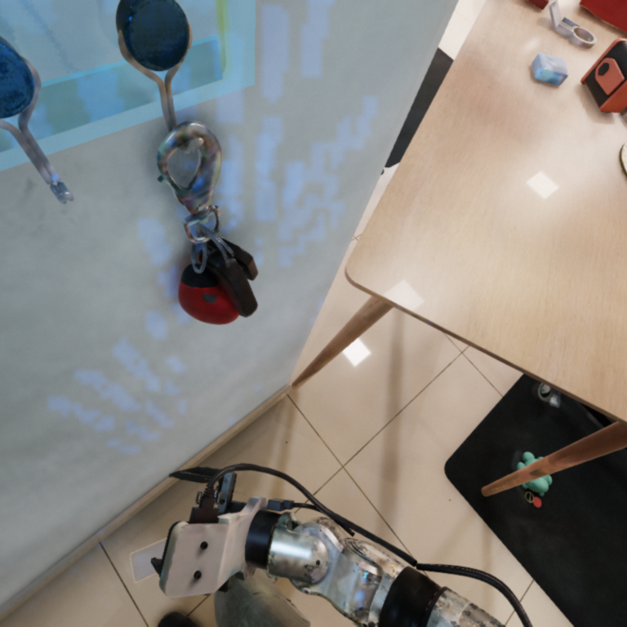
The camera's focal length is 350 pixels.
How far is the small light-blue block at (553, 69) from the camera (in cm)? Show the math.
Physical span ~ 7.4 cm
Opposite edges: (531, 63), (568, 74)
Span in the image = sqrt((568 - 531)**2 + (74 - 63)**2) = 39 px
Distance from the camera = focal length * physical span / span in the image = 350 * 7.4 / 39 = 66.4 cm
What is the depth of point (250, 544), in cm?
33.7
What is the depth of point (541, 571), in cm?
104.6
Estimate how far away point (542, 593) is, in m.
1.027
